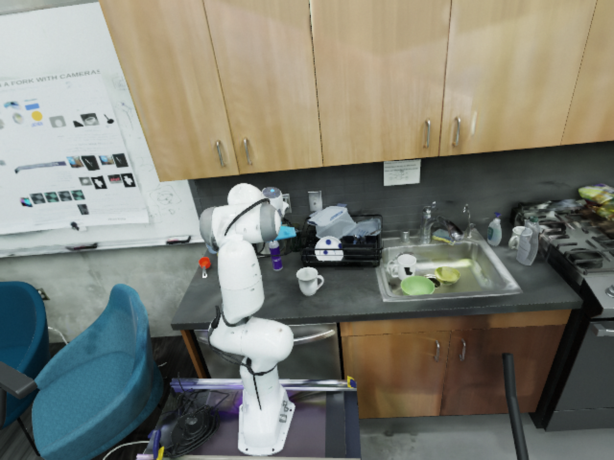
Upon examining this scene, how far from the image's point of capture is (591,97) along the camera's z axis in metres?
1.285

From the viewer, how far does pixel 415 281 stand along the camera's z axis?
5.443 feet

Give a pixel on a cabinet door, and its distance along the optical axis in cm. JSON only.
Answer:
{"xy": [279, 93], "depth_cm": 130.8}

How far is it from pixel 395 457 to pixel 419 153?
4.779 ft

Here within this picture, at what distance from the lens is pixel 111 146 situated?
6.121 ft

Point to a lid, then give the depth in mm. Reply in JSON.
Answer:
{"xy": [329, 218], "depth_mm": 1727}

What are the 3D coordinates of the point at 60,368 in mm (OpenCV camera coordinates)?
(-1289, 726, 1878)

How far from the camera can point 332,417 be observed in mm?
1138

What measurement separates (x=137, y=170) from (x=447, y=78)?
5.211ft

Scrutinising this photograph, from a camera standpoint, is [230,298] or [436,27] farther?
[436,27]

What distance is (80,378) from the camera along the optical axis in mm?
1849

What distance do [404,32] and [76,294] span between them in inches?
99.42

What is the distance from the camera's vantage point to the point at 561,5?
1148mm

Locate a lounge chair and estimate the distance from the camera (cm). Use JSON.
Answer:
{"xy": [67, 409], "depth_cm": 169.3}

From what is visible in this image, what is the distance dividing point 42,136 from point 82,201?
384 mm

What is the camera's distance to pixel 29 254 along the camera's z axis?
2.207 m

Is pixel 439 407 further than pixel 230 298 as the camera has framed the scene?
Yes

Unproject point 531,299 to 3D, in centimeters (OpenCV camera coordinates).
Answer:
(86.8, 26.9, 138.9)

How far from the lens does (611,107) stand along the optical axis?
1.301m

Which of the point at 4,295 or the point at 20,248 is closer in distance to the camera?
the point at 4,295
